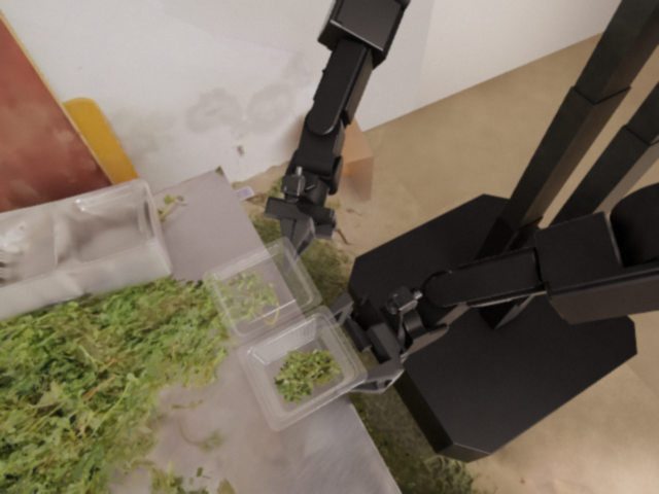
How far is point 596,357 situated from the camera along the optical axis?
109.4 cm

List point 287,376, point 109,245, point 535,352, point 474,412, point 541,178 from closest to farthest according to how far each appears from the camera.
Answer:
point 287,376 < point 109,245 < point 541,178 < point 474,412 < point 535,352

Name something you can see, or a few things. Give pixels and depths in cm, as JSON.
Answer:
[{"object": "clear plastic container", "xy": [251, 300], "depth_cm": 58.1}]

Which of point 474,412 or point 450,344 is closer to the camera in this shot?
point 474,412

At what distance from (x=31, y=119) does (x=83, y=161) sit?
0.546ft

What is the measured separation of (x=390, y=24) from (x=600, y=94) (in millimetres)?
315

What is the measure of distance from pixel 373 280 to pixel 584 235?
2.501 feet

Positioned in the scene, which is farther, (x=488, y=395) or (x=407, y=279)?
(x=407, y=279)

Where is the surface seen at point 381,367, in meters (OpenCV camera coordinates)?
(0.066, 0.153, 0.539)

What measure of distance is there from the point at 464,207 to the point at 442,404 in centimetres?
61.7

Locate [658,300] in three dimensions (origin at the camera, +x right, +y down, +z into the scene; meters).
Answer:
(0.350, 0.056, 0.454)

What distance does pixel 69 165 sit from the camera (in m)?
1.209

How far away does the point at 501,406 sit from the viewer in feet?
3.403

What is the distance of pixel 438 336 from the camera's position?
0.623 metres

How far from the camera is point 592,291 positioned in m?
0.456

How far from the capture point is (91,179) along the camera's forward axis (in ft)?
4.165

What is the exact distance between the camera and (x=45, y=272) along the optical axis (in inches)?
23.27

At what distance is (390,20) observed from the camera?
25.28 inches
